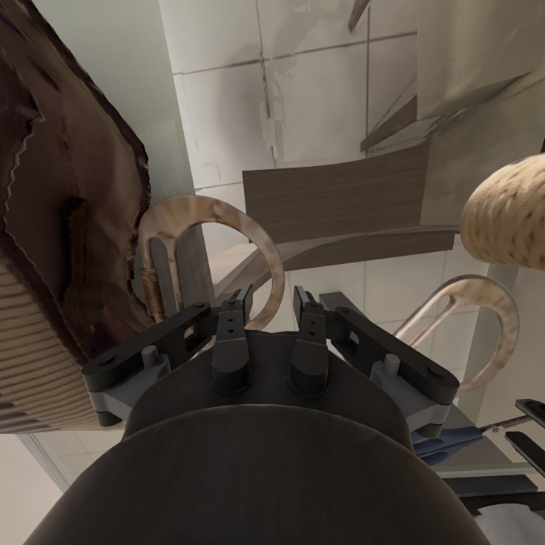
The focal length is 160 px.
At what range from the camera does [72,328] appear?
0.171 m

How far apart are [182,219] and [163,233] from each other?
0.075ft

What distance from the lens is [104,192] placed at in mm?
135

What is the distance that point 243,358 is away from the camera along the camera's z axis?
5.5cm

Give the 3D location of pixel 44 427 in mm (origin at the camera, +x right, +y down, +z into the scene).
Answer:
(-167, 113, 122)

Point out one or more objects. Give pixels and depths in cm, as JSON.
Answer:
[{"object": "marbled ring handle", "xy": [466, 286], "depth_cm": 16.8}]

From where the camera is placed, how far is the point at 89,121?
0.112 m

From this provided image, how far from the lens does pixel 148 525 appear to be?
0.048ft

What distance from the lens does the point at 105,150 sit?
122mm

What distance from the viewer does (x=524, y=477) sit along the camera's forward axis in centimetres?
27.7

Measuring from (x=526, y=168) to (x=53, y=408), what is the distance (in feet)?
1.236

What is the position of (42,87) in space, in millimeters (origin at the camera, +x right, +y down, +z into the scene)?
(-140, -112, 100)

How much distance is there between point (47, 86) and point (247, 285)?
0.576ft

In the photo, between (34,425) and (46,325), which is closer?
(46,325)

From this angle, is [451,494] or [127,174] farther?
[127,174]

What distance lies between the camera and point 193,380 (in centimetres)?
5.6

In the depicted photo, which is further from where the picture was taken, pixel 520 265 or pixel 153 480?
pixel 520 265

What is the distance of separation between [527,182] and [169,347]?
9.90 inches
